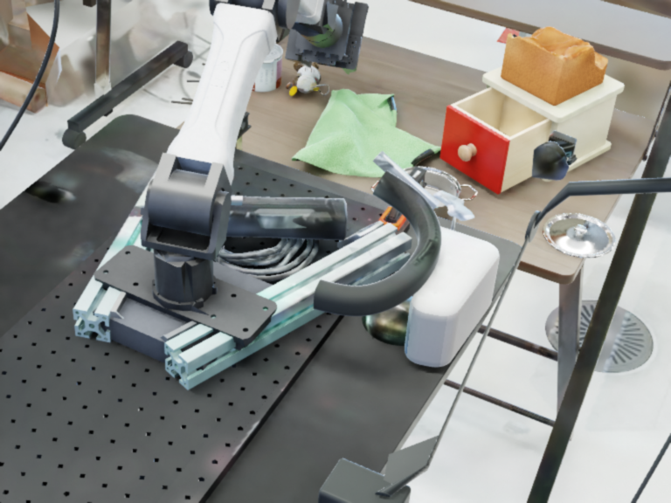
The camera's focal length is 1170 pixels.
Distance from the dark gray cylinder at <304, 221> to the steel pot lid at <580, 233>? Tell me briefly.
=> Somewhere around 42 centimeters.
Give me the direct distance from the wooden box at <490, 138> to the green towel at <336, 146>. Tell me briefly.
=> Somewhere around 22 centimeters.
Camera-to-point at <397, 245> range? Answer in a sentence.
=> It's roughly 136 centimeters from the lens.
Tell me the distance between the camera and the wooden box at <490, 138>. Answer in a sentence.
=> It's roughly 160 centimeters from the lens.
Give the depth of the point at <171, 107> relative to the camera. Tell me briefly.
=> Somewhere near 309 centimeters.
